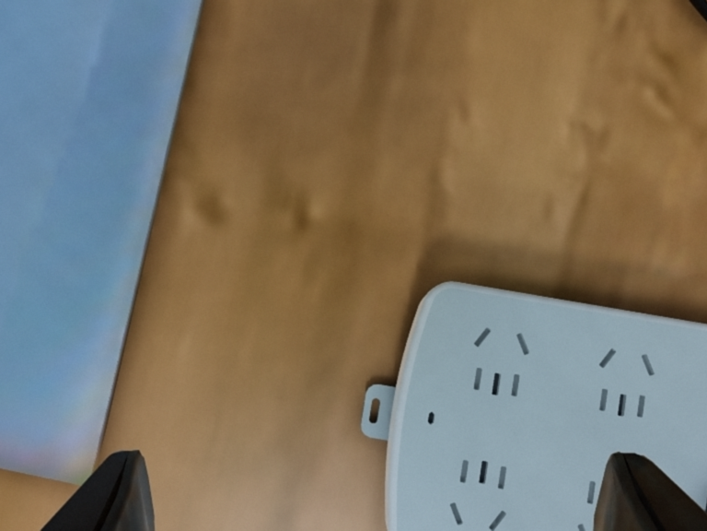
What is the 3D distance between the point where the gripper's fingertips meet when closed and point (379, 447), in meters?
0.244

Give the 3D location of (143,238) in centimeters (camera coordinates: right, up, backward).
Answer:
(-7.6, 1.0, -34.0)

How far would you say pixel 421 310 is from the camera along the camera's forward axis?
1.050 feet

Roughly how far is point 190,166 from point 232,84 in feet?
0.115

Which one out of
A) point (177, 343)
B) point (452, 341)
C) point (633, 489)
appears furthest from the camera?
point (177, 343)

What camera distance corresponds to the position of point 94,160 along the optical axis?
0.342m

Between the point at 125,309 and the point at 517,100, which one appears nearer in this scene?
the point at 125,309

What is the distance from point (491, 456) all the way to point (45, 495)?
0.158 meters

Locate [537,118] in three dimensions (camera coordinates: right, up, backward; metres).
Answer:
(0.069, 0.055, -0.359)

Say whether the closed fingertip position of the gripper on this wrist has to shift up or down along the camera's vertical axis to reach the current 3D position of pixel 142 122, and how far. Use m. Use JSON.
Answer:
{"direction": "up", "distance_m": 0.078}

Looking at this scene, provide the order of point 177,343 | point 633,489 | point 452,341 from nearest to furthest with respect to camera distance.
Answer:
point 633,489
point 452,341
point 177,343

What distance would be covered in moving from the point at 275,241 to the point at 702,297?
0.160 metres

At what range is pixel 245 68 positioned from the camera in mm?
356

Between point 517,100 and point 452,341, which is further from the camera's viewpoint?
point 517,100

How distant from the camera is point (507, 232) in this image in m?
0.354

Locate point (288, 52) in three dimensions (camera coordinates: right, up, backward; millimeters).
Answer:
(-25, 80, -357)

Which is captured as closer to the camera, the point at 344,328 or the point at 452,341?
the point at 452,341

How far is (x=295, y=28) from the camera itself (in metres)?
0.359

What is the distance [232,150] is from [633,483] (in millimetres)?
275

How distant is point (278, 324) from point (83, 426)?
7.7 cm

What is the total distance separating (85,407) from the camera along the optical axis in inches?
13.08

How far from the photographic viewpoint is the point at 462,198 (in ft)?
1.163

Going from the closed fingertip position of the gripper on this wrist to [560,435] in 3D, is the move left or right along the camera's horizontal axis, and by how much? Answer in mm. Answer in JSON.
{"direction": "right", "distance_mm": 67}

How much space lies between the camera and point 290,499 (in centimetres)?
34.0

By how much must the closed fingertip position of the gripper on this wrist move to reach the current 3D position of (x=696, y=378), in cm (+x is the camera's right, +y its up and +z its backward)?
(11.3, -1.2, -21.7)

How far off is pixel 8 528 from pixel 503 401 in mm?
179

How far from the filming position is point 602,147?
35.9cm
